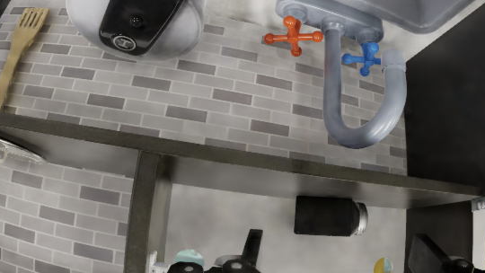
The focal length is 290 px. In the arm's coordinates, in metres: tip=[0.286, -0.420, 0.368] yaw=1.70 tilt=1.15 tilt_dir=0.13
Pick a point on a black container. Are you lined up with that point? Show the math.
Black container: at (346, 220)
Where the gripper would land if lowered straight down: above the picture
Error right in the picture ≈ 0.022 m
Error up in the picture ≈ -0.081 m
Picture right, in the arm's axes = (cos(yaw), sin(yaw)) = (cos(1.70), sin(1.70)) = (-0.129, 0.992)
Picture up, in the arm's axes = (-sin(yaw), cos(yaw)) = (-0.992, -0.129)
Move = error right * picture right + error up * picture up = 0.022 * (-0.129, 0.992) + (-0.081) * (-0.992, -0.129) = (0.078, 0.032) m
New position = tip + move = (0.286, -0.420) + (0.078, 0.032) = (0.364, -0.388) m
Length of the move = sqrt(0.078^2 + 0.032^2) = 0.084 m
Lined up (within 0.02 m)? 0.084 >= 0.02, so no
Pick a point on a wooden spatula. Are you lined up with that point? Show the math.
Wooden spatula: at (33, 17)
Where the gripper would land if lowered straight down: above the picture
Error right in the picture ≈ -0.356 m
Error up in the picture ≈ -0.004 m
Picture right, in the arm's axes = (cos(yaw), sin(yaw)) = (cos(1.70), sin(1.70)) = (-0.129, 0.992)
Picture up, in the arm's axes = (-sin(yaw), cos(yaw)) = (-0.992, -0.129)
Move = error right * picture right + error up * picture up = -0.356 * (-0.129, 0.992) + (-0.004) * (-0.992, -0.129) = (0.050, -0.353) m
New position = tip + move = (0.286, -0.420) + (0.050, -0.353) = (0.336, -0.773) m
Length of the move = sqrt(0.050^2 + (-0.353)^2) = 0.357 m
Lined up (within 0.02 m)? 0.357 >= 0.02, so no
